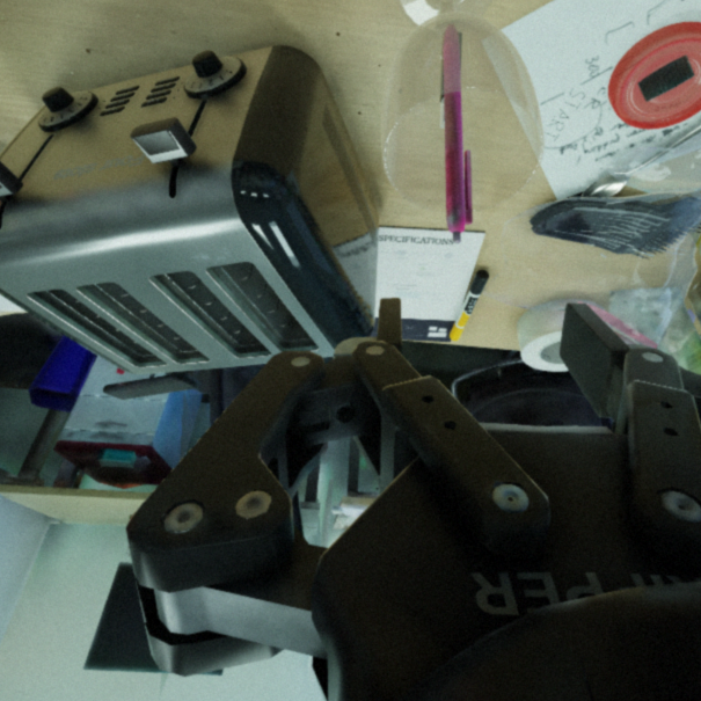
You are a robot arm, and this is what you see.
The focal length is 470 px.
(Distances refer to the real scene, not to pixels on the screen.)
Tell me how far it is between point (305, 212) and point (151, 86).
Answer:
19.5 cm
Tell me how far it is between point (351, 209) and point (458, 263).
Answer:
23.8 cm
Tell me how far it is between point (403, 489) and point (225, 294).
Answer:
31.1 cm
If I'm looking through this camera, how far away is point (305, 212)?
Answer:
31.2 cm
quick q: point (198, 163) farther from cam than point (351, 209)? True or false?
Answer:
False
I'm trying to tell which is farther from the camera, point (403, 489) or point (151, 86).
Answer:
Point (151, 86)
Ranking point (225, 294) and point (458, 263) by distance from the camera, which comes out farther?
Answer:
Point (458, 263)
